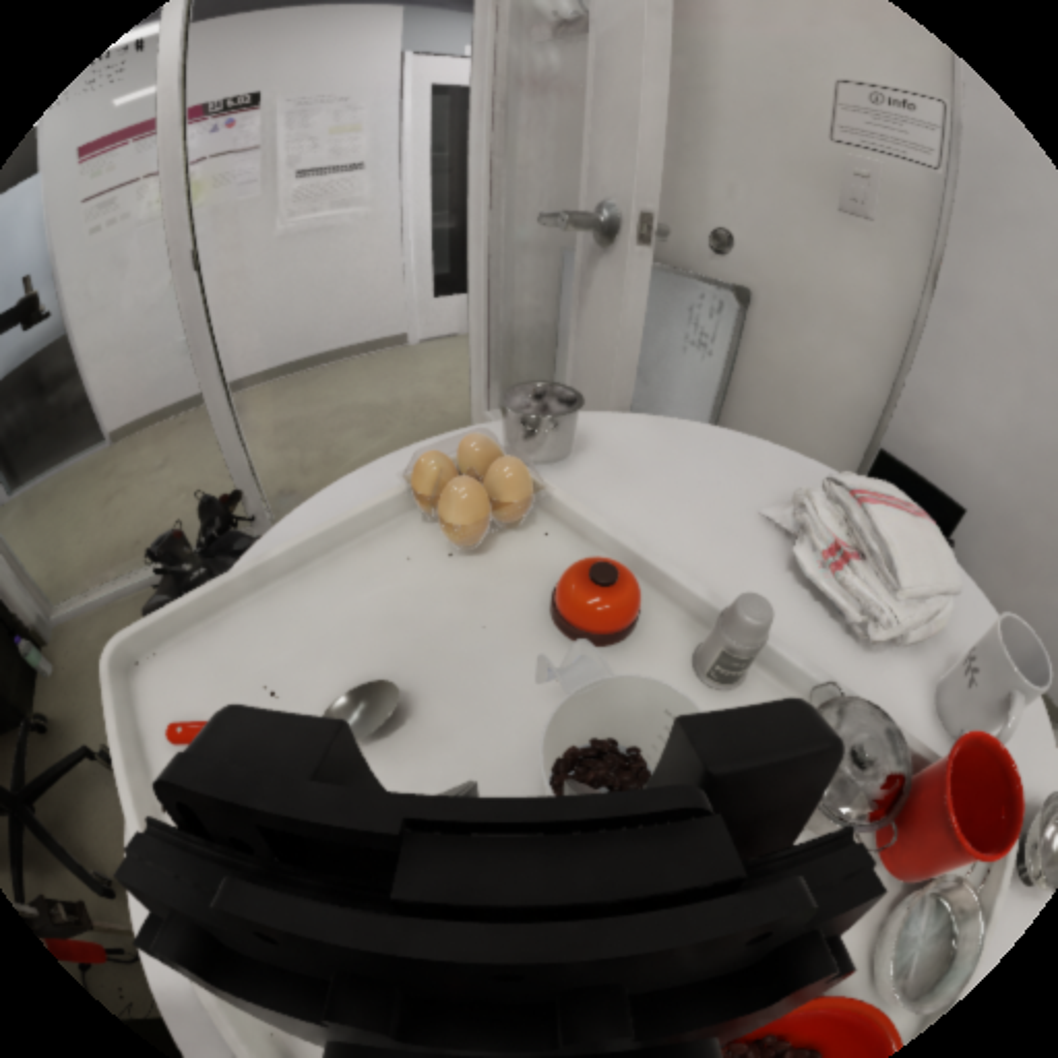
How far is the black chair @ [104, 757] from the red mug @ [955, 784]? 160.4cm
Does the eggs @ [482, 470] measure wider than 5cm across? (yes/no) yes
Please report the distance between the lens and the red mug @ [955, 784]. 17.1cm
